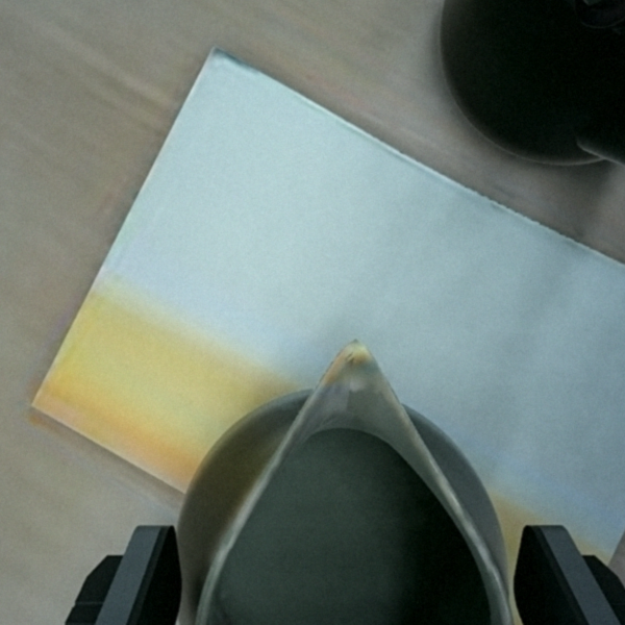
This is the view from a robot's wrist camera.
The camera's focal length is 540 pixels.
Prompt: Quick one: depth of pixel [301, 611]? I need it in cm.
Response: 16.1 cm, roughly.

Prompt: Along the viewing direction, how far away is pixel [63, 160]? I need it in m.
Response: I'd estimate 0.205 m.

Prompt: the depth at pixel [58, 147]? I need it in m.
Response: That's 0.206 m.

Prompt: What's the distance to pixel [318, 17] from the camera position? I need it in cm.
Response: It's roughly 20.6 cm from the lens.

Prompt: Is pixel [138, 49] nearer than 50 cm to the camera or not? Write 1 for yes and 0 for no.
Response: 1

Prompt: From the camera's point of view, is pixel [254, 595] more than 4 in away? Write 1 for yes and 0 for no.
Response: 1

